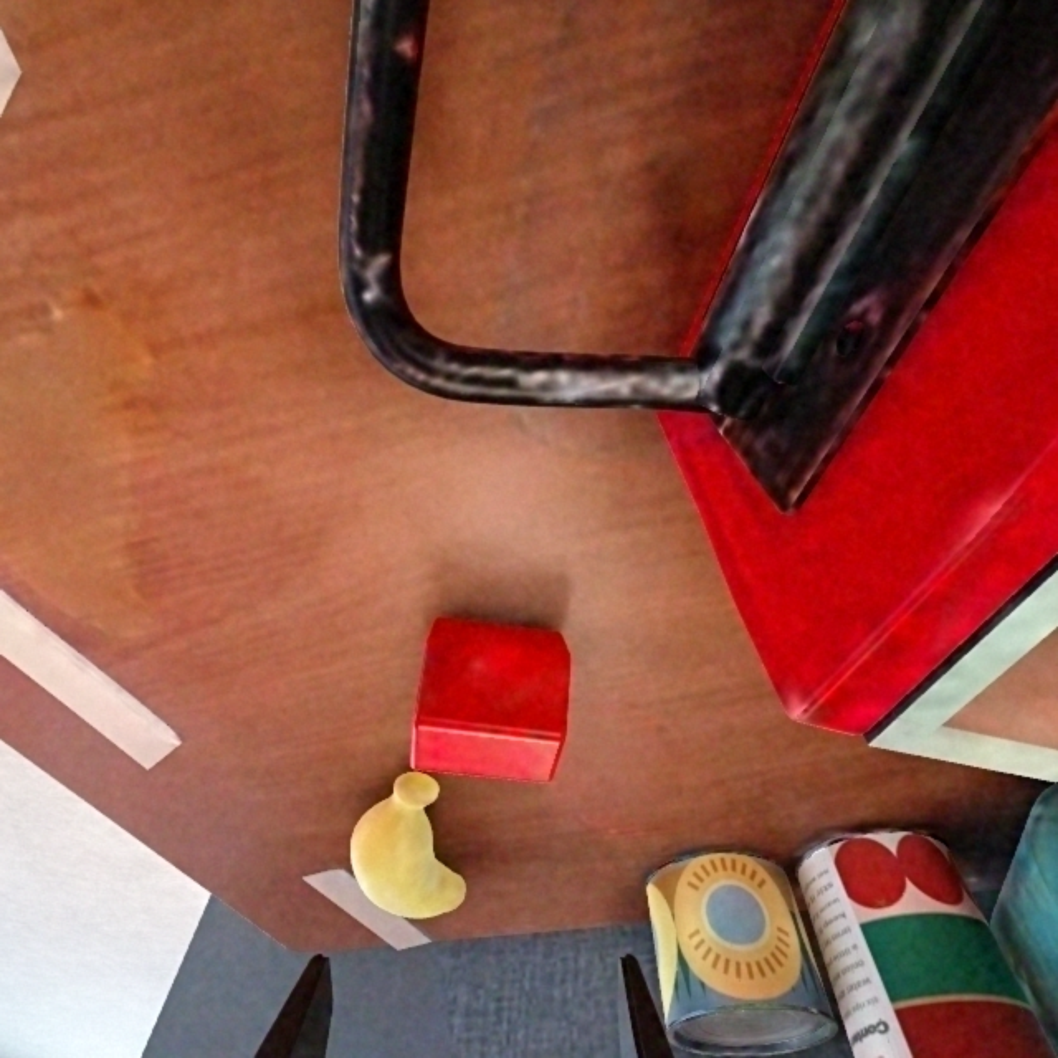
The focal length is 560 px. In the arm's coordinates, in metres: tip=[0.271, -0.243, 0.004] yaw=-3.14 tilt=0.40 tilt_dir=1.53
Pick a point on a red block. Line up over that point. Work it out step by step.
Red block: at (468, 710)
Spot straight below the gripper: (493, 743)
Gap right in the picture ≈ -0.006 m
Gap up in the picture ≈ 0.008 m
Picture right, in the arm's axes = (cos(yaw), sin(yaw)) = (cos(-3.14), sin(-3.14)) = (-1.000, -0.002)
Picture up, in the arm's axes = (-sin(yaw), cos(yaw)) = (0.002, -1.000)
Move = gap right × picture right + gap up × picture up = -0.006 × (-1.000, -0.002) + 0.008 × (0.002, -1.000) = (0.006, -0.008) m
Goal = tip + move = (0.271, -0.243) + (0.006, -0.008) = (0.277, -0.251) m
Distance to move = √(0.006² + (-0.008)²) = 0.010 m
Lined up before moving (within 0.02 m)? 0.010 < 0.02, so yes
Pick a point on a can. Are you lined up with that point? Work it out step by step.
Can: at (710, 984)
Spot straight below the gripper: (493, 743)
Gap right in the picture ≈ 0.078 m
Gap up in the picture ≈ -0.139 m
Picture right, in the arm's axes = (cos(yaw), sin(yaw)) = (cos(-3.14), sin(-3.14)) = (-1.000, -0.002)
Picture up, in the arm's axes = (-sin(yaw), cos(yaw)) = (0.002, -1.000)
Move = gap right × picture right + gap up × picture up = 0.078 × (-1.000, -0.002) + (-0.139) × (0.002, -1.000) = (-0.078, 0.139) m
Goal = tip + move = (0.271, -0.243) + (-0.078, 0.139) = (0.193, -0.104) m
Distance to move = √((-0.078)² + 0.139²) = 0.159 m
Lined up (within 0.02 m)? 0.159 ≥ 0.02, so no
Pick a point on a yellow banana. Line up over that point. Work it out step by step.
Yellow banana: at (384, 875)
Spot straight below the gripper: (493, 743)
Gap right in the picture ≈ -0.046 m
Gap up in the picture ≈ -0.103 m
Picture right, in the arm's axes = (cos(yaw), sin(yaw)) = (cos(-3.14), sin(-3.14)) = (-1.000, -0.002)
Picture up, in the arm's axes = (-sin(yaw), cos(yaw)) = (0.002, -1.000)
Move = gap right × picture right + gap up × picture up = -0.046 × (-1.000, -0.002) + (-0.103) × (0.002, -1.000) = (0.046, 0.103) m
Goal = tip + move = (0.271, -0.243) + (0.046, 0.103) = (0.317, -0.140) m
Distance to move = √(0.046² + 0.103²) = 0.113 m
Lined up before moving (within 0.02 m)? 0.113 ≥ 0.02, so no
